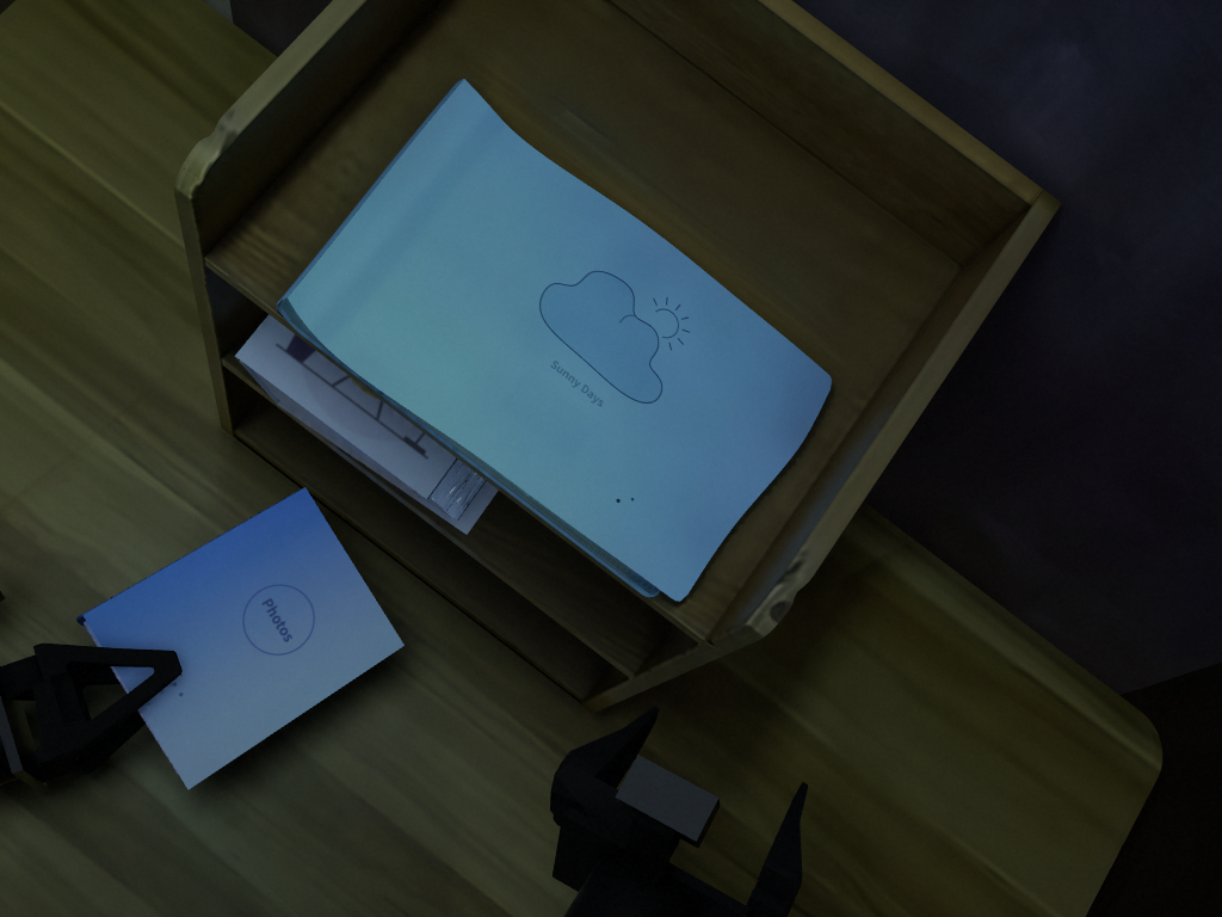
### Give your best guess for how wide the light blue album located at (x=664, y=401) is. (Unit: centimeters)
approximately 15.2 cm

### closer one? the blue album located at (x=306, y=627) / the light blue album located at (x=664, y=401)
the light blue album

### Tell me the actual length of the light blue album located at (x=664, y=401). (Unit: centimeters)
approximately 24.1 cm

